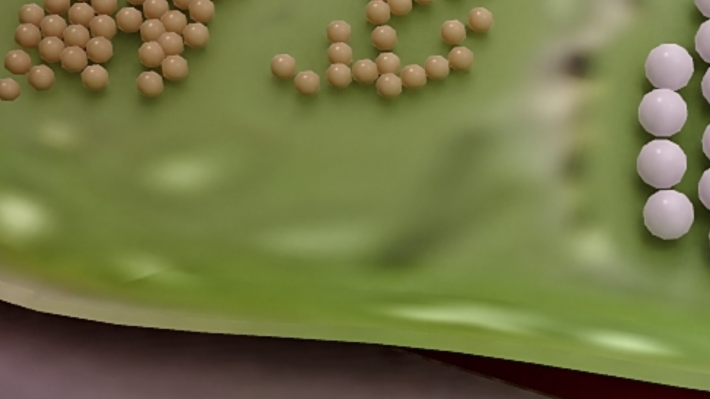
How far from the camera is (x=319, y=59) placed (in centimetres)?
18.6

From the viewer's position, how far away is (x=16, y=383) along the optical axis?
0.557 feet

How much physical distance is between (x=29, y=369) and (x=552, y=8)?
0.075 m

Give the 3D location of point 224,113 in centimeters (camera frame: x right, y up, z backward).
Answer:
(-1.6, 1.0, -18.3)

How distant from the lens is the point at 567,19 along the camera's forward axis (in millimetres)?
186

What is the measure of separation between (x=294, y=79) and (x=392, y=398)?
0.042 metres

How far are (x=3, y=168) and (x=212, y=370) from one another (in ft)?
0.111

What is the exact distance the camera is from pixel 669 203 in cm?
17.0

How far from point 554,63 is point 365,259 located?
0.112 feet

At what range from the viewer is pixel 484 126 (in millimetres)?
181

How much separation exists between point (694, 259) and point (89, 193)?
0.070 m

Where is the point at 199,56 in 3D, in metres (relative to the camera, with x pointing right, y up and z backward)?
(-0.019, 0.017, -0.186)

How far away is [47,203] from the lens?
0.578 ft

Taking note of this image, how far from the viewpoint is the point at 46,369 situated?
170 millimetres

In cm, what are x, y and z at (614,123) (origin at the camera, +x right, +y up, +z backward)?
(3.1, 0.9, -18.1)

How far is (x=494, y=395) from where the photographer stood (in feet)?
0.547

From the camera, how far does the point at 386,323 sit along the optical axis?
15.7 centimetres

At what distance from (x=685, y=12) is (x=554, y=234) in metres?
0.034
